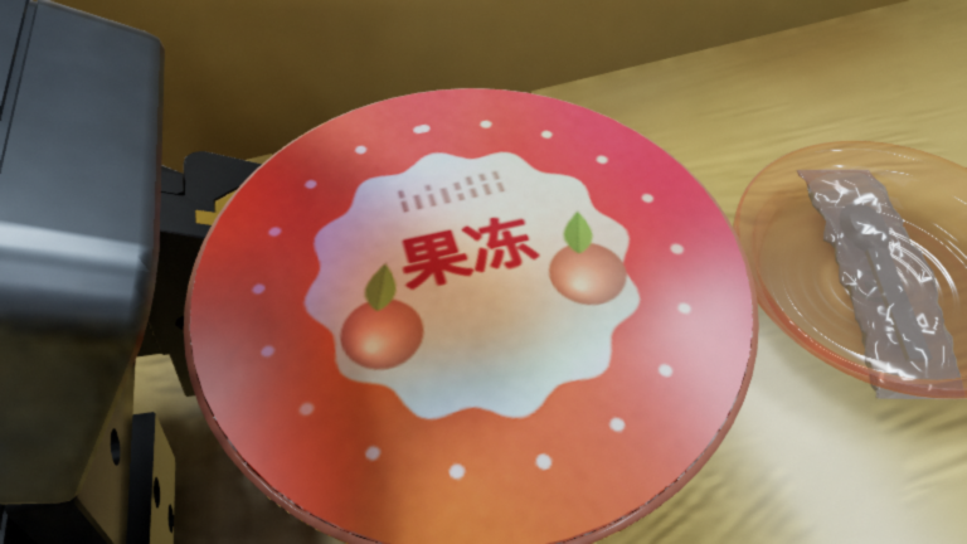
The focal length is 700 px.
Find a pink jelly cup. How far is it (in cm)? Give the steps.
Position in the image: (607, 340)
Opposite edges: (183, 316), (757, 316)
Size in pixels = 757 - 183 = 574 px
Actual size ≈ 8.6 cm
Distance = focal length × actual size / size in pixels = 700 × 8.6 / 574 = 10.5 cm
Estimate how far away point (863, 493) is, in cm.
17.4
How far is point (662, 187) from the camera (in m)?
0.120
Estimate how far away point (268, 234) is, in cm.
11.4
